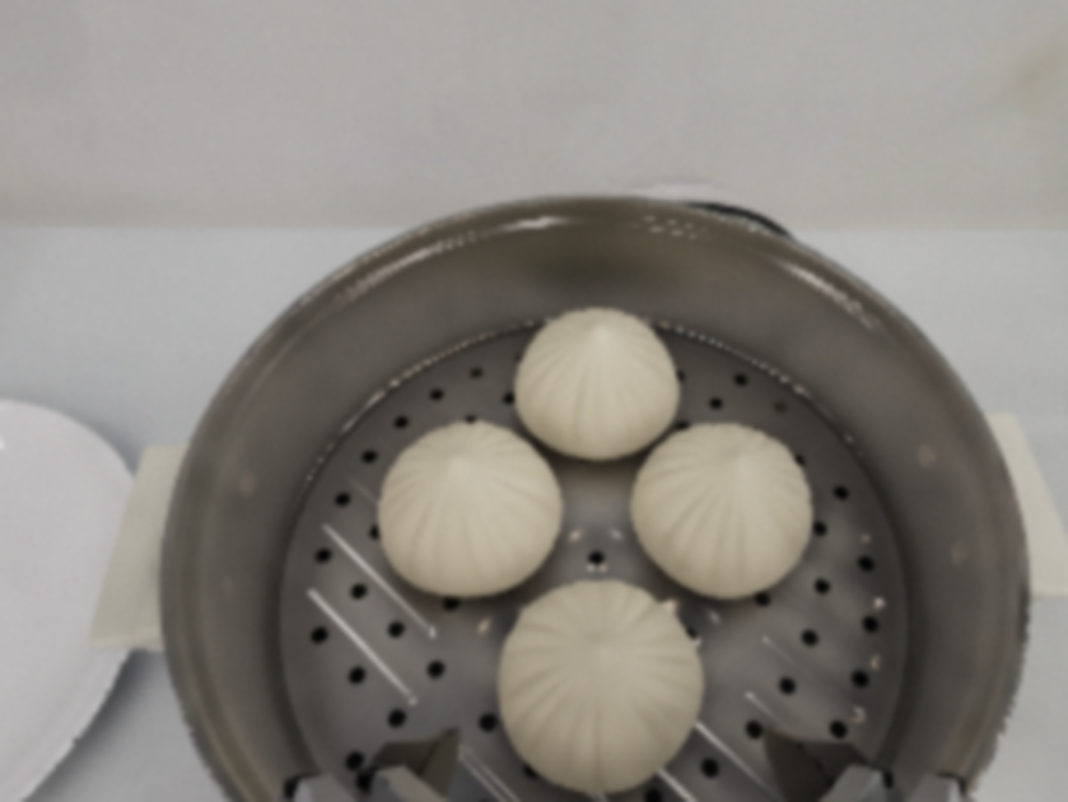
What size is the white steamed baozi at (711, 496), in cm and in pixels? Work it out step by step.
Physical span ≈ 7.4 cm
Edges: (660, 445), (787, 572)
Apparent span = sqrt((787 - 660)^2 + (572 - 445)^2) = 180 px
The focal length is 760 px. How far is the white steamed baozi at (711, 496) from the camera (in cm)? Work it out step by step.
Depth = focal length * physical span / apparent span = 760 * 7.4 / 180 = 31.2 cm
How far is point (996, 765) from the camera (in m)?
0.429
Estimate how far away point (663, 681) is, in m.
0.266
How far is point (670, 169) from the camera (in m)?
0.617
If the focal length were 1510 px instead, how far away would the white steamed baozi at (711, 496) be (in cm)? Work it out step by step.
Depth = focal length * physical span / apparent span = 1510 * 7.4 / 180 = 62.1 cm
